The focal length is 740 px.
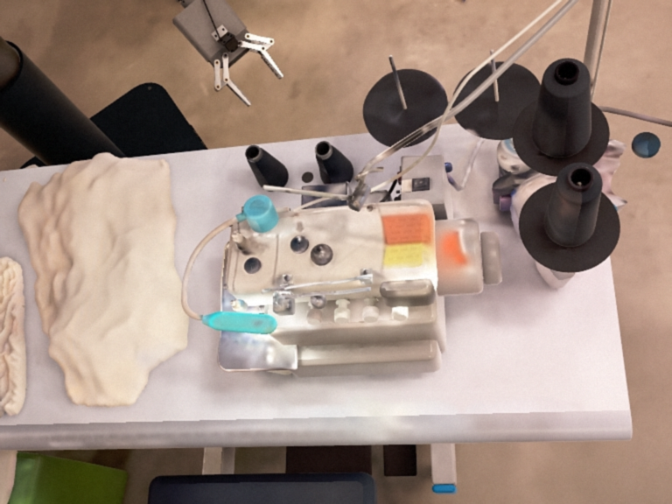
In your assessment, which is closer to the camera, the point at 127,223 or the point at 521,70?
the point at 521,70

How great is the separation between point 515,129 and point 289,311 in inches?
15.78

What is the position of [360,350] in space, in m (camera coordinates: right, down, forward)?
(0.037, 0.145, 1.094)

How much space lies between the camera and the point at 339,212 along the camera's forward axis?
1.009m

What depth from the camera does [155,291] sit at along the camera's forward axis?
50.09 inches

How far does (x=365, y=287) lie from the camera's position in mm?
983

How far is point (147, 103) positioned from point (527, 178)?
134.9 centimetres

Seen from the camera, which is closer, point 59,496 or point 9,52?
point 9,52

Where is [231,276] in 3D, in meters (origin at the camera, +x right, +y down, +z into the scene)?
(-0.142, 0.034, 1.009)

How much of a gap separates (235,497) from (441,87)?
2.810 ft

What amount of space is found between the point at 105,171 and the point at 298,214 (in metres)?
0.535

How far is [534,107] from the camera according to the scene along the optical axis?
102.9 centimetres

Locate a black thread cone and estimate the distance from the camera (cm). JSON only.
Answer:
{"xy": [563, 209], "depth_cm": 85.8}

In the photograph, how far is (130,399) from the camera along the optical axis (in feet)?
4.073

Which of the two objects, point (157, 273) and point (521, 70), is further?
point (157, 273)

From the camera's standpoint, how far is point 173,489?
4.775 feet

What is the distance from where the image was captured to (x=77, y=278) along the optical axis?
1302 millimetres

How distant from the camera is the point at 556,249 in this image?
37.49 inches
